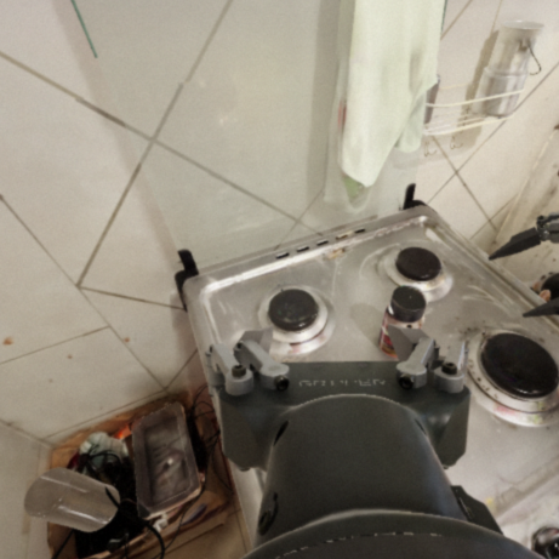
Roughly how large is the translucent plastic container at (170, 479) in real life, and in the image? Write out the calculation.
True span: about 26.7 cm
Edges: (150, 413), (171, 509)
Apparent span = sqrt((171 - 150)^2 + (509 - 413)^2) = 98 px
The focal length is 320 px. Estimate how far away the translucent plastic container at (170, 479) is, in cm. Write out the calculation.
Depth = focal length * true span / apparent span = 320 * 26.7 / 98 = 87.2 cm
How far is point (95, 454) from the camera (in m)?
0.927
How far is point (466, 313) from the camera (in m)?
0.504
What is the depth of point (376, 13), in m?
0.431
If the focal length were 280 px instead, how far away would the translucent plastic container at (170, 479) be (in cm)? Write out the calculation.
Depth = focal length * true span / apparent span = 280 * 26.7 / 98 = 76.3 cm
